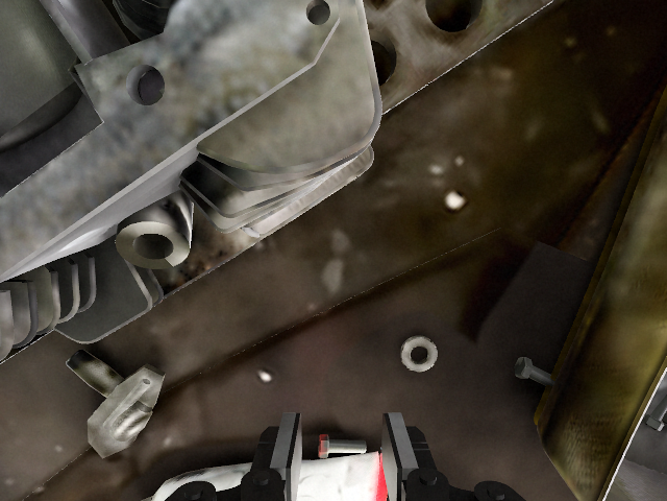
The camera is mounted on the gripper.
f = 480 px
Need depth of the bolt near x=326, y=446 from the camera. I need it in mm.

199

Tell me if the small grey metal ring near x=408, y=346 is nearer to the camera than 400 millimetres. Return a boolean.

true

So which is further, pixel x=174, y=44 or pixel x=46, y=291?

pixel x=46, y=291

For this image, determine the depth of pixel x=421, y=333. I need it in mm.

200

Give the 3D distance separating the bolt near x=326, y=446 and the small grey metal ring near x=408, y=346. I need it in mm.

53

